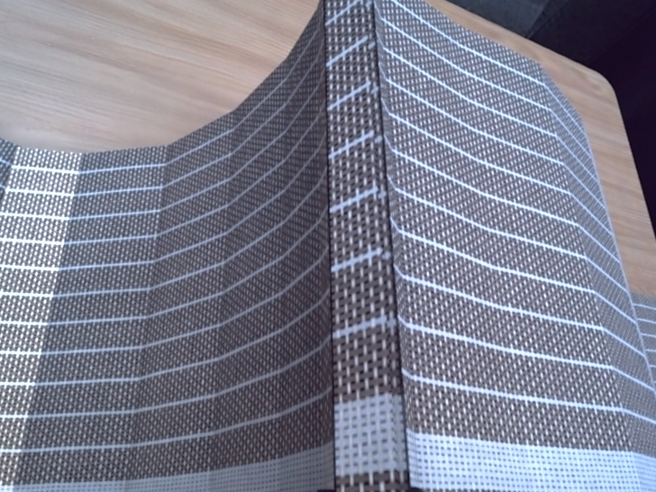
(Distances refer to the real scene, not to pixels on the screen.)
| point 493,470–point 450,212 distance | 0.070 metres |
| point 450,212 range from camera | 0.168 metres |
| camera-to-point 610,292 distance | 0.207 metres |
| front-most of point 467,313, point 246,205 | point 467,313 |
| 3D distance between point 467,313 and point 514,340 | 0.020 metres |
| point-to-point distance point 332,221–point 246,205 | 0.115 metres |
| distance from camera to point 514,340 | 0.164 metres |
